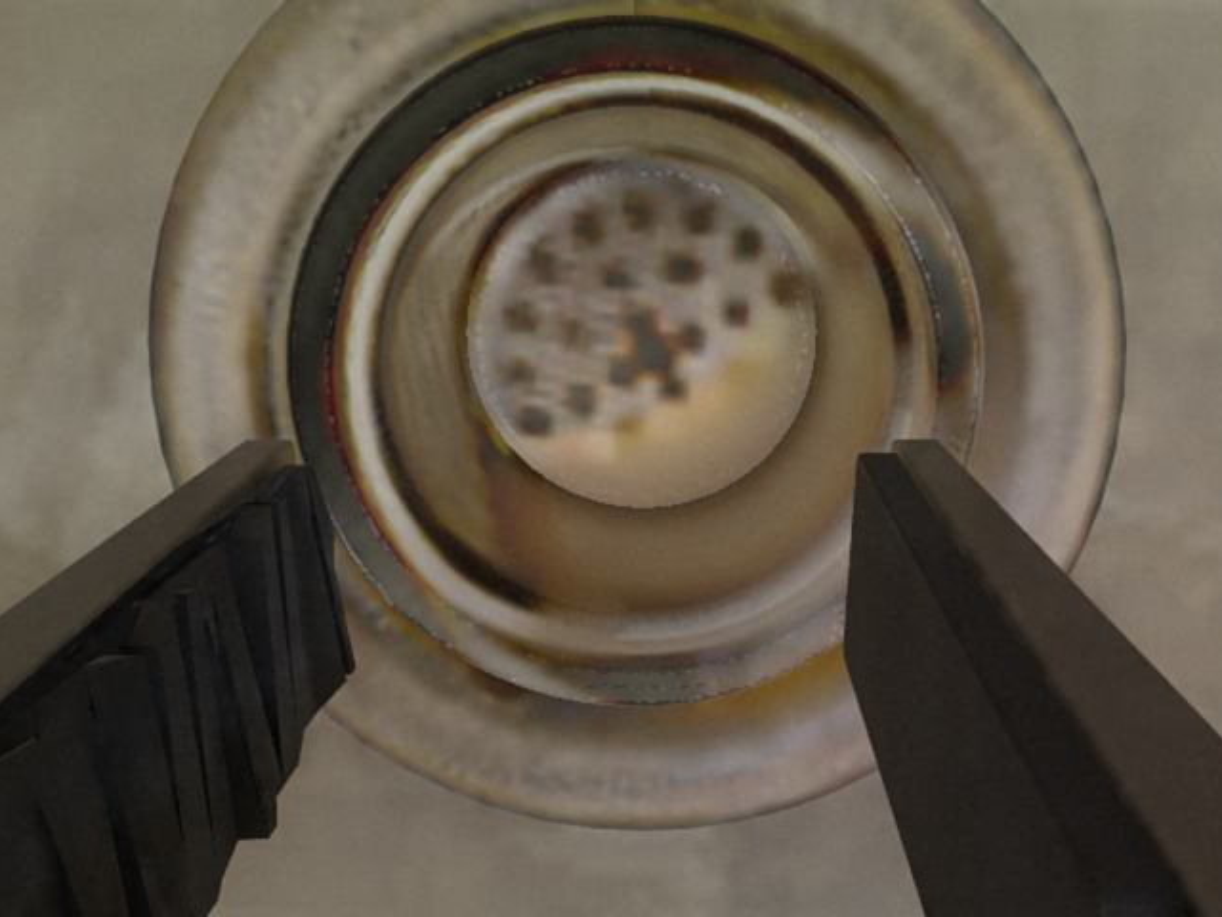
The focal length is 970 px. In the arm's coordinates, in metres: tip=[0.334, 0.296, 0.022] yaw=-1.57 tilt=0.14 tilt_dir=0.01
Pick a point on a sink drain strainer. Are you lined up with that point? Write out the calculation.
Sink drain strainer: at (625, 383)
Where the gripper would land: (629, 409)
Offset right in the picture: about 0.000 m
Offset up in the picture: about 0.004 m
Picture right, in the arm's axes = (cos(yaw), sin(yaw)) = (cos(-1.57), sin(-1.57)) = (0.001, -1.000)
Picture up, in the arm's axes = (-sin(yaw), cos(yaw)) = (1.000, 0.001)
Move = offset right * picture right + offset up * picture up = 0.000 * (0.001, -1.000) + 0.004 * (1.000, 0.001) = (0.004, 0.000) m
New position = tip + move = (0.334, 0.296) + (0.004, 0.000) = (0.338, 0.296) m
Distance to move = sqrt(0.004^2 + 0.000^2) = 0.004 m
Lined up (within 0.02 m)? 0.004 < 0.02, so yes
